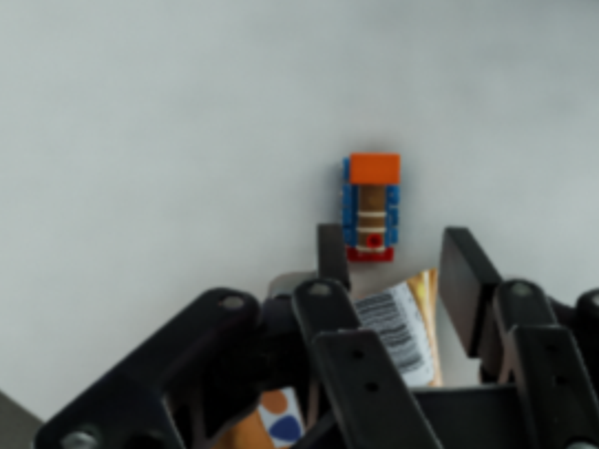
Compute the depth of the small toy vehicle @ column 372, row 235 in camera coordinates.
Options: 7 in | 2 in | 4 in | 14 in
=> 7 in
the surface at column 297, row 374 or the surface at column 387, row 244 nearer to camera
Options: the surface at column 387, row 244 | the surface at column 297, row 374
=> the surface at column 297, row 374
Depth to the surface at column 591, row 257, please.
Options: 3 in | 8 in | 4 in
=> 8 in
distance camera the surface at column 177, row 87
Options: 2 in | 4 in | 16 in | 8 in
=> 8 in
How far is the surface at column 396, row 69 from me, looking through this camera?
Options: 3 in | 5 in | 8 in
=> 8 in
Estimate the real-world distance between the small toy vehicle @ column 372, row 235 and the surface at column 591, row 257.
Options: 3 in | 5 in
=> 3 in
